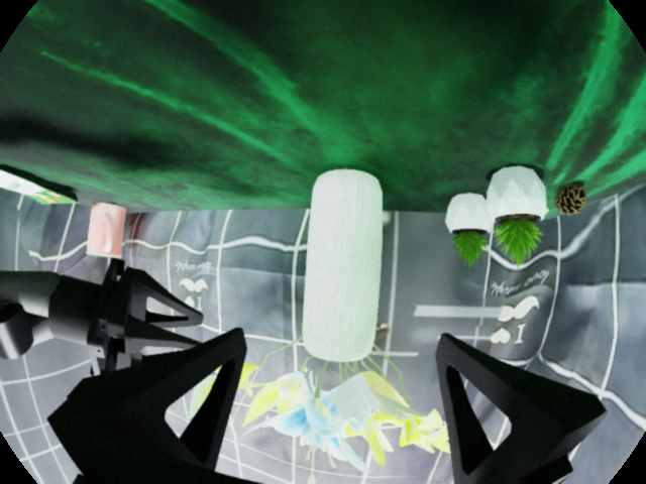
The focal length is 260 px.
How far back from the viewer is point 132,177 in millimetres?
273

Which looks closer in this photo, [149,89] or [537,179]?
[149,89]

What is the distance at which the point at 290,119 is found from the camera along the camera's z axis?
15.5cm

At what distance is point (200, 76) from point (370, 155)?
0.144 metres

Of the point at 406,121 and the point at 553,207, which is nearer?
the point at 406,121

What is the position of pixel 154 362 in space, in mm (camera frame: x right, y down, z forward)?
(-51, 37, 61)

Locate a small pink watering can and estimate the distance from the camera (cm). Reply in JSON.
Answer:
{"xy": [109, 219], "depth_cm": 40.9}

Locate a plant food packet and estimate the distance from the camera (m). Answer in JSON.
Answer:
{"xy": [42, 195], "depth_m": 0.262}

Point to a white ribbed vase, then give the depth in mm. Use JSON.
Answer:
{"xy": [353, 316], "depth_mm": 218}

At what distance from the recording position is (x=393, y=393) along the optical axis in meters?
0.233

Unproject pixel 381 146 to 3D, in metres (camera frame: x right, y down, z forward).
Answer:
(0.044, -0.073, 0.185)

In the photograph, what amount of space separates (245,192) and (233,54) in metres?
0.260

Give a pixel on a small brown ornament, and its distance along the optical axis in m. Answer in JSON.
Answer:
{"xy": [564, 201], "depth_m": 0.176}

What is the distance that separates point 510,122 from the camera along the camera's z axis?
118 mm

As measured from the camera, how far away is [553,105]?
8.7cm

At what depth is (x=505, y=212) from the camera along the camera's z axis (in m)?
0.177

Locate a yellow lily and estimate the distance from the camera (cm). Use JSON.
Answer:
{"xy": [285, 398], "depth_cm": 26.1}

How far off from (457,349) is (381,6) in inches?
5.17

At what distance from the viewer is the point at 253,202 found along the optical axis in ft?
1.324

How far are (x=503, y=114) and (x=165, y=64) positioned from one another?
187 millimetres

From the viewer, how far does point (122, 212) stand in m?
0.473

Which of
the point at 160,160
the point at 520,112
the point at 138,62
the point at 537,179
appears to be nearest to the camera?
the point at 138,62

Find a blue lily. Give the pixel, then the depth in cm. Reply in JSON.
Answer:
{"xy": [289, 422], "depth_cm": 21.2}
